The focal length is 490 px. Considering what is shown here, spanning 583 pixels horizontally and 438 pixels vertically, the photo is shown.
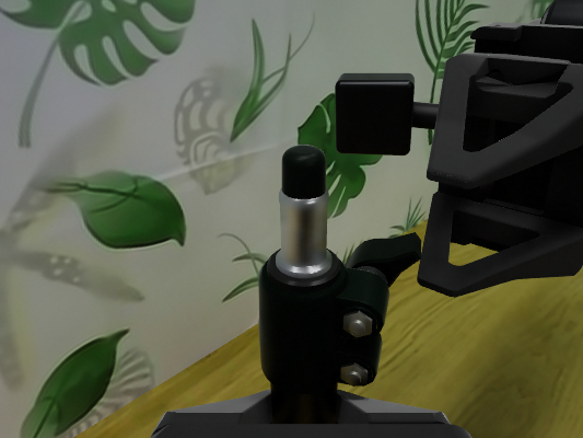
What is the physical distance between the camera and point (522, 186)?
0.749ft

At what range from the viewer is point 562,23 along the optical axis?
256 mm

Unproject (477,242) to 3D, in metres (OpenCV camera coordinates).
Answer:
(0.087, 0.011, 0.226)

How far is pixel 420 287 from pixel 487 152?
0.468 m

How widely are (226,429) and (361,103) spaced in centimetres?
19.5

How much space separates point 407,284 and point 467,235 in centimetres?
39.8

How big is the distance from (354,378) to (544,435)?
36.9cm

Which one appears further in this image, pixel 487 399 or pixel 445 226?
pixel 487 399

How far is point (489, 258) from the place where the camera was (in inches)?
6.94

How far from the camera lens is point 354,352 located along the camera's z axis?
5.56 inches

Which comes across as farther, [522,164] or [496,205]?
[496,205]

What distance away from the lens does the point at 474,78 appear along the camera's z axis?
0.186 m

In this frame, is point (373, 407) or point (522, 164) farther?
point (522, 164)

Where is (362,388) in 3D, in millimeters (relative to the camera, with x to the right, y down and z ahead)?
(68, 162, 465)

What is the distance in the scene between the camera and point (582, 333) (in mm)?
520

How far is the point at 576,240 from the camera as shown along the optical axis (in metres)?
0.188

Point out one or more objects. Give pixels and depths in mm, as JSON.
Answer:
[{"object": "black tripod stand", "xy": [324, 336], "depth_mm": 136}]

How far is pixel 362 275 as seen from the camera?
0.459 feet
